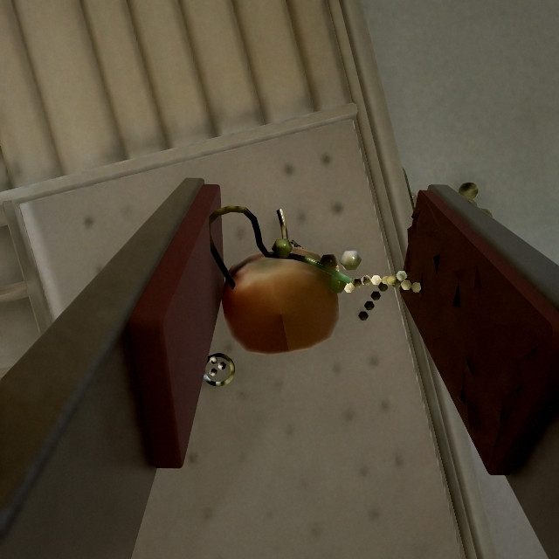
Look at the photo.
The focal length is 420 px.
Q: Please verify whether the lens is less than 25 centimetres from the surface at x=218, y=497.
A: yes
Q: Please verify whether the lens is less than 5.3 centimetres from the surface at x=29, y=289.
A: no
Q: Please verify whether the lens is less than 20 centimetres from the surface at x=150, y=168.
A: yes
